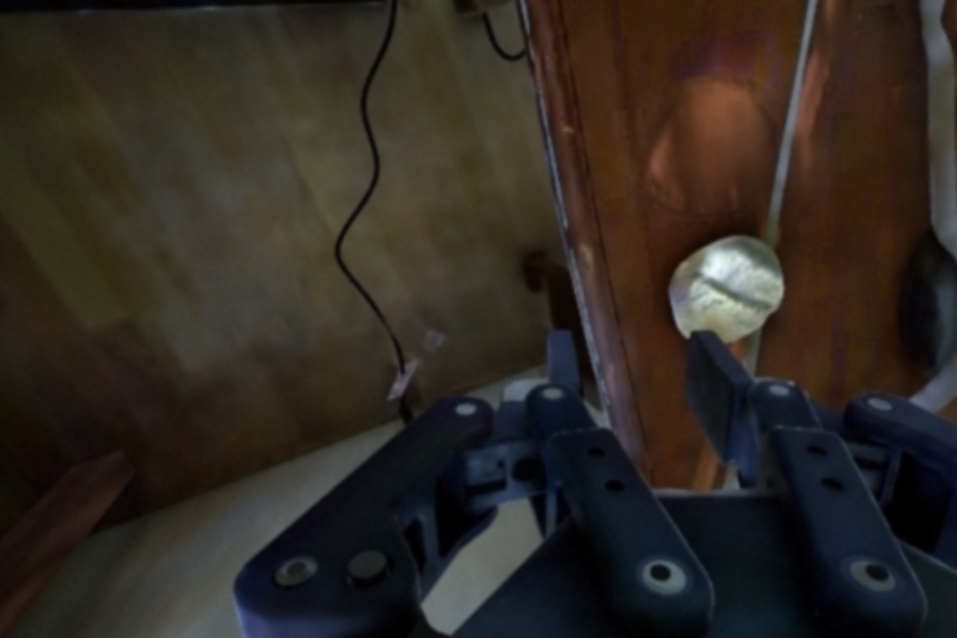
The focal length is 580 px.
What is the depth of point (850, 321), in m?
0.350
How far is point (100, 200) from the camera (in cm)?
71.3
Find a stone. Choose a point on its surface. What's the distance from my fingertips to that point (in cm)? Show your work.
Where the fingertips would meet: pixel (629, 360), depth ≈ 17.1 cm
Stone: pixel (713, 274), depth ≈ 29.3 cm
Forward = object depth − fingertip depth = 29.3 − 17.1 = 12.2 cm
Right of the fingertips ≈ 6.2 cm
Down from the fingertips ≈ -3.5 cm
Straight-line distance = √(forward² + right² + down²) = √(12.2² + 6.2² + (-3.5)²) = 14.1 cm
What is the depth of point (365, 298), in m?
0.809
